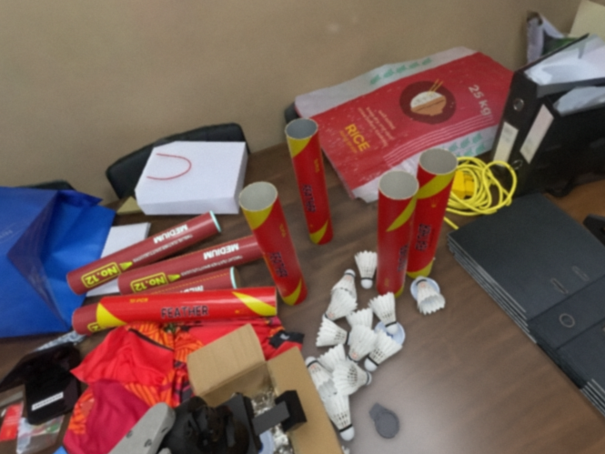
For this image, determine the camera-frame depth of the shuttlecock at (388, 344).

26.4 inches

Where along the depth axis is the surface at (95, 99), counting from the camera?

44.7 inches

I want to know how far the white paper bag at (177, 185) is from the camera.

38.2 inches

